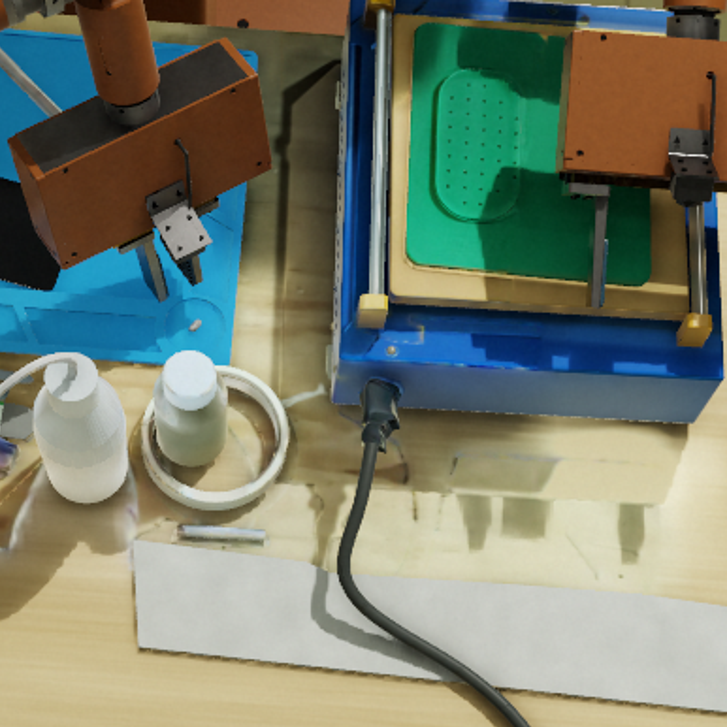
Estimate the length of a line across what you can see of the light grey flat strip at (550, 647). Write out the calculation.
Real size ≈ 7.4 cm
Edges: (545, 693), (557, 587)
Size in pixels = √((557 - 545)² + (693 - 587)²) = 107 px
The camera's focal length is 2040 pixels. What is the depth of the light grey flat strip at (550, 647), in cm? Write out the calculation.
Distance from the camera = focal length · real size / size in pixels = 2040 · 7.4 / 107 = 141.1 cm
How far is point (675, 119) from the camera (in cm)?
128.0
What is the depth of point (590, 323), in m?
1.377
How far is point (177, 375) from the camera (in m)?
1.317
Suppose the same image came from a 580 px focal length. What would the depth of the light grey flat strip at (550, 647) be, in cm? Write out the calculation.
Distance from the camera = focal length · real size / size in pixels = 580 · 7.4 / 107 = 40.1 cm
